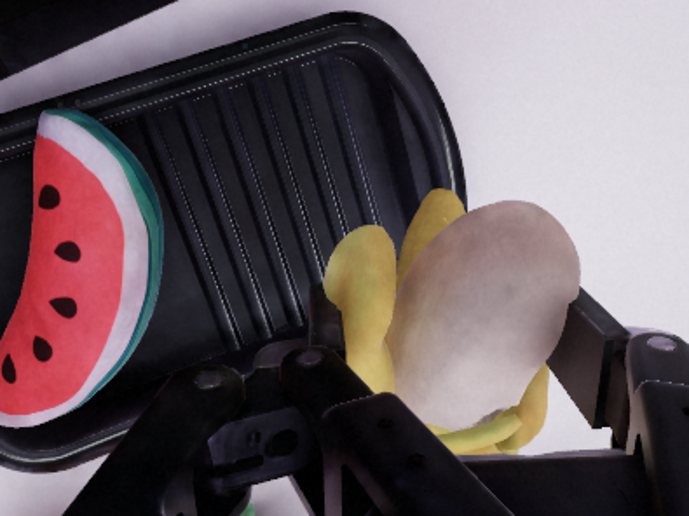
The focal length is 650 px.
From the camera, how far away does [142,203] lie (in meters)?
0.25

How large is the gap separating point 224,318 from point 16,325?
9.4 cm

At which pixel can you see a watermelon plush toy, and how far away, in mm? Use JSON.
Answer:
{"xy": [100, 217], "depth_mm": 241}

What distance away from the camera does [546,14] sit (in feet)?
1.07

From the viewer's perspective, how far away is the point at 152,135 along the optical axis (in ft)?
0.94

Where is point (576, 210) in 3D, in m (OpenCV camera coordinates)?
(0.127, -0.026, 0.361)

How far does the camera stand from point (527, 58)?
1.083ft

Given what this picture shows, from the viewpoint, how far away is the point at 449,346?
151 mm

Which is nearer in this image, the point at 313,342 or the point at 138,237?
the point at 313,342

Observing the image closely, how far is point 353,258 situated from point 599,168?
0.26m

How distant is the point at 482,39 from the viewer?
0.32 meters

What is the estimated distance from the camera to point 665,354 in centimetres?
12.1

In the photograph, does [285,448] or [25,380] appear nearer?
[285,448]

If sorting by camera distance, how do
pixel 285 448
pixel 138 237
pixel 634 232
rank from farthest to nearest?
pixel 634 232 → pixel 138 237 → pixel 285 448

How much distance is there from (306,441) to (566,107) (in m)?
0.28

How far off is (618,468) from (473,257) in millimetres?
61

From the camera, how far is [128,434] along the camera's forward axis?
99mm

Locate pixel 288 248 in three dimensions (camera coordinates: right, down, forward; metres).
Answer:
(-0.028, -0.005, 0.319)
